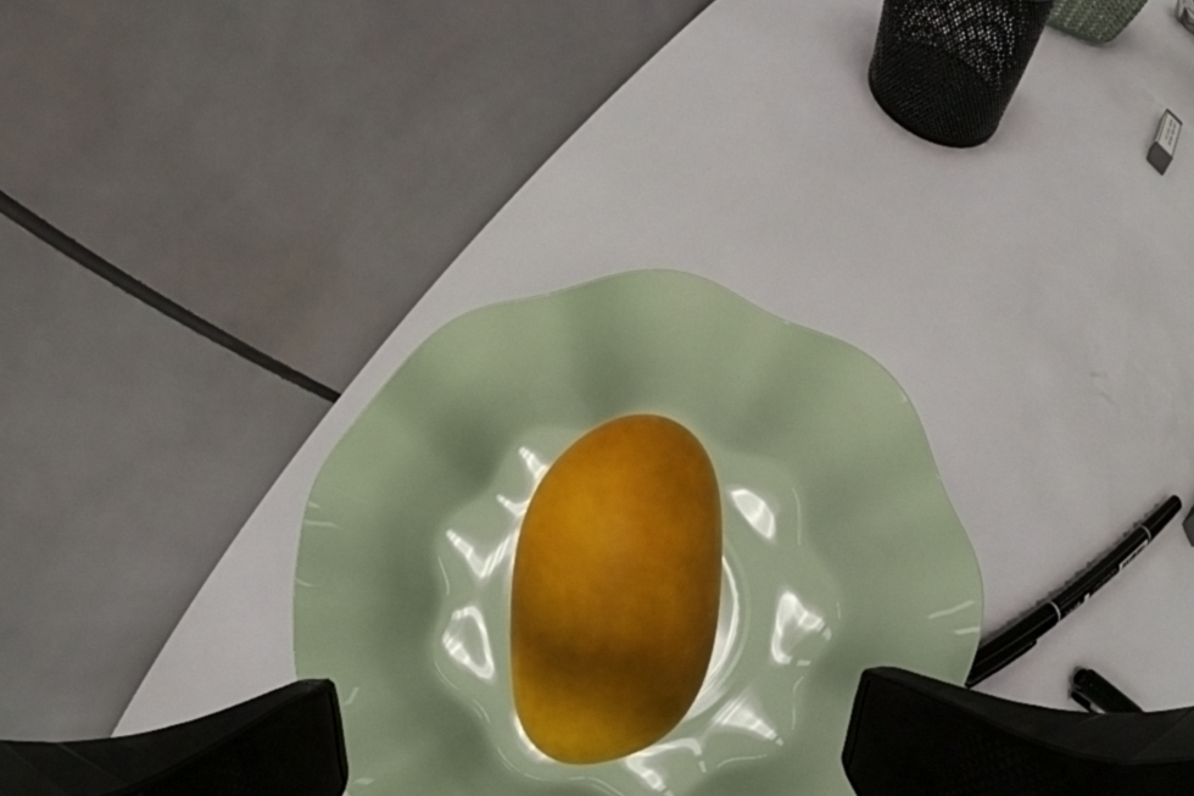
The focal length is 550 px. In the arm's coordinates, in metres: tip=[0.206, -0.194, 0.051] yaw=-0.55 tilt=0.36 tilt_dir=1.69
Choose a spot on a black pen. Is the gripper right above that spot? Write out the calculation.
Black pen: pixel (1084, 588)
Where the gripper would land: (641, 663)
Offset right in the picture ≈ 0.177 m
Offset up in the picture ≈ -0.005 m (as if seen from straight overhead; perspective puts the point's pixel above the landing spot)
Picture right, in the arm's axes = (cos(yaw), sin(yaw)) = (cos(-0.55), sin(-0.55)) = (0.853, -0.523)
Picture up, in the arm's axes = (-sin(yaw), cos(yaw)) = (0.523, 0.853)
Move = offset right * picture right + offset up * picture up = 0.177 * (0.853, -0.523) + (-0.005) * (0.523, 0.853) = (0.148, -0.097) m
Goal = tip + move = (0.206, -0.194) + (0.148, -0.097) = (0.354, -0.291) m
Distance to move = sqrt(0.148^2 + (-0.097)^2) = 0.177 m
Lined up (within 0.02 m)? 0.177 >= 0.02, so no
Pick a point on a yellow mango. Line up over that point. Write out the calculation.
Yellow mango: pixel (640, 516)
Where the gripper would land: (641, 663)
Offset right in the picture ≈ 0.002 m
Offset up in the picture ≈ 0.043 m
Picture right, in the arm's axes = (cos(yaw), sin(yaw)) = (cos(-0.55), sin(-0.55)) = (0.853, -0.523)
Picture up, in the arm's axes = (-sin(yaw), cos(yaw)) = (0.523, 0.853)
Move = offset right * picture right + offset up * picture up = 0.002 * (0.853, -0.523) + 0.043 * (0.523, 0.853) = (0.024, 0.036) m
Goal = tip + move = (0.206, -0.194) + (0.024, 0.036) = (0.230, -0.158) m
Distance to move = sqrt(0.024^2 + 0.036^2) = 0.043 m
Lined up already (within 0.02 m)? 0.043 >= 0.02, so no
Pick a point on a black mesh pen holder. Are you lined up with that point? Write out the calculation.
Black mesh pen holder: pixel (890, 76)
Where the gripper would land: (641, 663)
Offset right in the picture ≈ 0.137 m
Offset up in the picture ≈ 0.236 m
Picture right, in the arm's axes = (cos(yaw), sin(yaw)) = (cos(-0.55), sin(-0.55)) = (0.853, -0.523)
Picture up, in the arm's axes = (-sin(yaw), cos(yaw)) = (0.523, 0.853)
Move = offset right * picture right + offset up * picture up = 0.137 * (0.853, -0.523) + 0.236 * (0.523, 0.853) = (0.240, 0.130) m
Goal = tip + move = (0.206, -0.194) + (0.240, 0.130) = (0.446, -0.064) m
Distance to move = sqrt(0.240^2 + 0.130^2) = 0.273 m
Lined up (within 0.02 m)? 0.273 >= 0.02, so no
